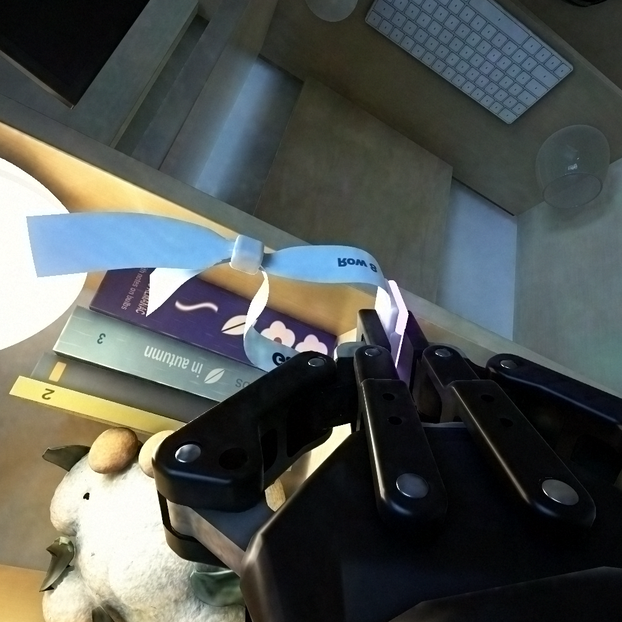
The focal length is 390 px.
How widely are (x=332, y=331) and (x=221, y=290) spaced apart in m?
0.106

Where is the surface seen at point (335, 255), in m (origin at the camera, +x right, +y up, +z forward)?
(0.009, 0.020, 0.140)

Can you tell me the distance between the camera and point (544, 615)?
1.33 inches

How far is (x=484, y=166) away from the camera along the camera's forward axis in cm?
71.1

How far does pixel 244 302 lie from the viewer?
0.326 metres

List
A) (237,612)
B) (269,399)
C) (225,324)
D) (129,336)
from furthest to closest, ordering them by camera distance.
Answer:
(225,324)
(129,336)
(237,612)
(269,399)

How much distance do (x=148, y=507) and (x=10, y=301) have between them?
0.161 m

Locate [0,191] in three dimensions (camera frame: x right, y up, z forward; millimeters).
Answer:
(-161, 62, 201)

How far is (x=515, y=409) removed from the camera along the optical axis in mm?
89

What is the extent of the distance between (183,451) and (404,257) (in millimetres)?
572

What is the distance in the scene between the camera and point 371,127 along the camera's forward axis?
66.5 cm

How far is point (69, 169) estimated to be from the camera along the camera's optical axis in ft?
0.740

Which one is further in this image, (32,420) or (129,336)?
(32,420)

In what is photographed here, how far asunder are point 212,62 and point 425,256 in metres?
0.450

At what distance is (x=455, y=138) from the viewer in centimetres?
67.3

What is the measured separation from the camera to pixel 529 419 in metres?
0.119

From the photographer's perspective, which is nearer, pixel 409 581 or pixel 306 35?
pixel 409 581
